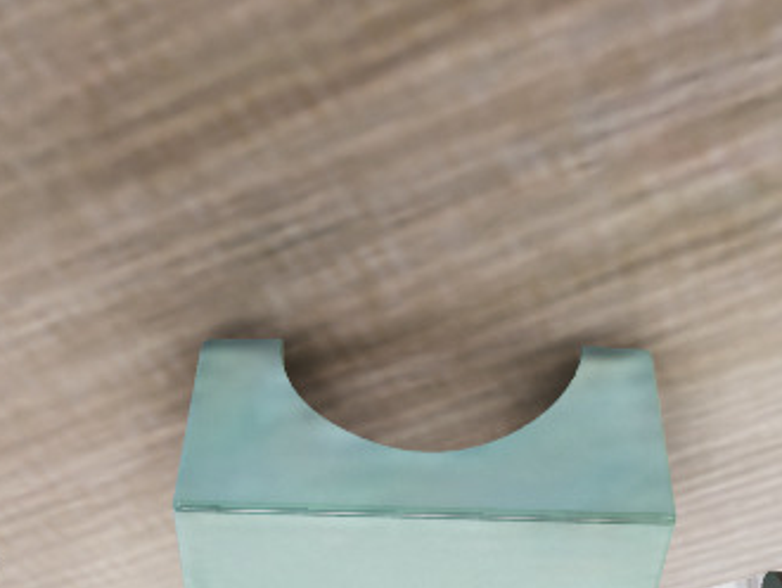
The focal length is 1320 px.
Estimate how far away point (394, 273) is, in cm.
17.0
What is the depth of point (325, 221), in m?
0.17
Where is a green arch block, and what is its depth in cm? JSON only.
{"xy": [479, 518], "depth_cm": 15.7}
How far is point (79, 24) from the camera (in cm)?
14.7
